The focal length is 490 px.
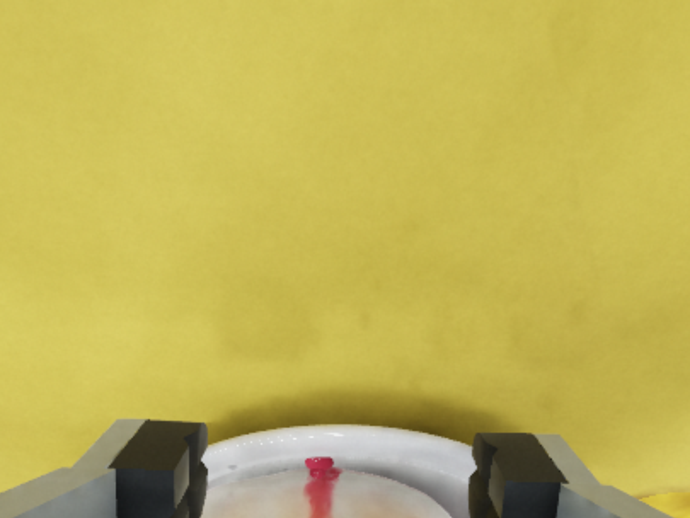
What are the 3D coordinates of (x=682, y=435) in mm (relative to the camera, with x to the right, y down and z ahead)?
(92, 48, 131)

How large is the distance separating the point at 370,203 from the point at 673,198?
2.15 inches

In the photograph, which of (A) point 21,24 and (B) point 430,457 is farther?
(B) point 430,457

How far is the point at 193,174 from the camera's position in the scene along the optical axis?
0.09 m

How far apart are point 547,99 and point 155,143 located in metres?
0.06

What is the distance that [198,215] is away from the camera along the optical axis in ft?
0.30

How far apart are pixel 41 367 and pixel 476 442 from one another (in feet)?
0.33

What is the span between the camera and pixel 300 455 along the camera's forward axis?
0.12 metres

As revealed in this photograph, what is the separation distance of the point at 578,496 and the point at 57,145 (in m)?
0.10

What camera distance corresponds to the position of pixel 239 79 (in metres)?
0.08

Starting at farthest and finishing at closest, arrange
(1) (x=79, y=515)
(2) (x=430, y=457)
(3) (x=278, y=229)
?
1. (2) (x=430, y=457)
2. (3) (x=278, y=229)
3. (1) (x=79, y=515)

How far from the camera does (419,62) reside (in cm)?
7.4

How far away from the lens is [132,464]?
73 mm

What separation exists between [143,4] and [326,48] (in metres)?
0.03

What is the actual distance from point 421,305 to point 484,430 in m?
0.05

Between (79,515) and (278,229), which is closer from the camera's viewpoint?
(79,515)

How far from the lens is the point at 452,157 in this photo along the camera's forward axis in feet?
0.27

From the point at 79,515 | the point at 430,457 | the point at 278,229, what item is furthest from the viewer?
the point at 430,457

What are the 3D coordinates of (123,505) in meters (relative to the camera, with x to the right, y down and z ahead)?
(-0.032, 0.035, 0.073)

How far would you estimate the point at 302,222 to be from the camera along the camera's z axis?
0.09 metres

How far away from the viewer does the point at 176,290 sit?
103mm

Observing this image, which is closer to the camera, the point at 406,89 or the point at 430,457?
the point at 406,89

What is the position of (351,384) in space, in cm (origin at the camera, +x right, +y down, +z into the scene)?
(0.2, 3.0, 12.0)
